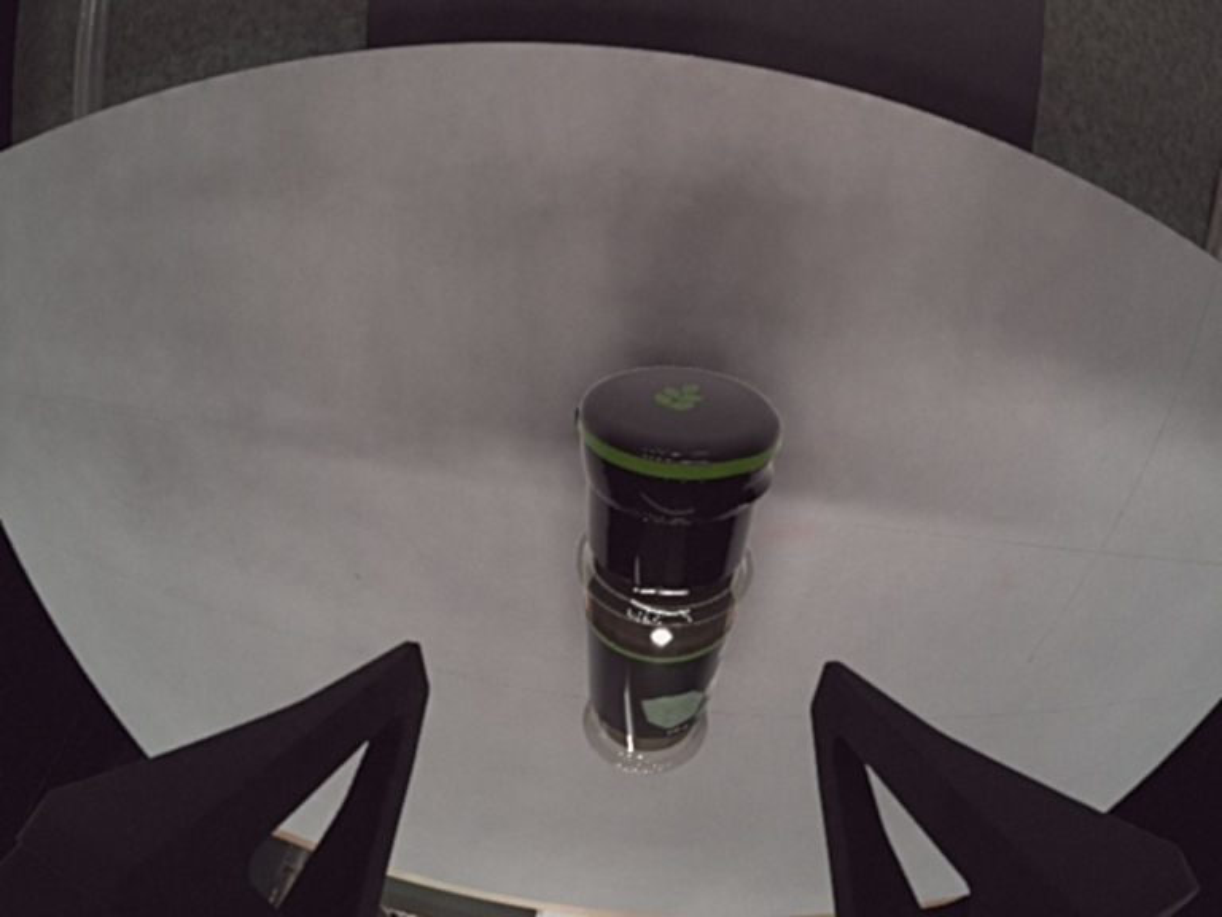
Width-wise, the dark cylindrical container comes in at 0.040 m.
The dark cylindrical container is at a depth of 0.102 m.
